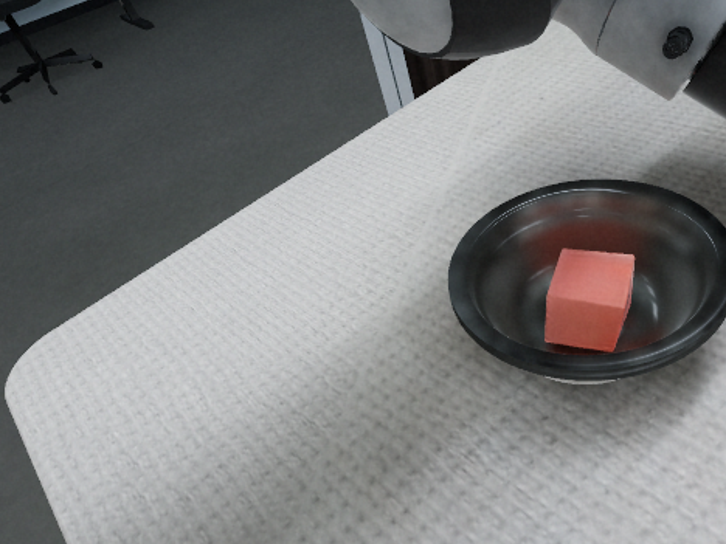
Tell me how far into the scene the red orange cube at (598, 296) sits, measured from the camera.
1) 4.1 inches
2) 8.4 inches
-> 2)
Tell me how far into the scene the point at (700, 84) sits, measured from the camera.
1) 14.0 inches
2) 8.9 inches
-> 2)
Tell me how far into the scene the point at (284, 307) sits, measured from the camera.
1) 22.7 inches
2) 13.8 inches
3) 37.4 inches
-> 2)
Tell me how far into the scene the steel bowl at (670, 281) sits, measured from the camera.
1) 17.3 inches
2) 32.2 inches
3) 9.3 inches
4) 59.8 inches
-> 3)
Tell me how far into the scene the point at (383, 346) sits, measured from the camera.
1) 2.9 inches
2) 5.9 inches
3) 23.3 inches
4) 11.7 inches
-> 4)
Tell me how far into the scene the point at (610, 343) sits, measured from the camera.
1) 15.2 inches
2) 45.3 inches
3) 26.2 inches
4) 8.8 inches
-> 4)
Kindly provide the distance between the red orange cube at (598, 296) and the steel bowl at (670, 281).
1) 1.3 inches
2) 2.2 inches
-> 2)
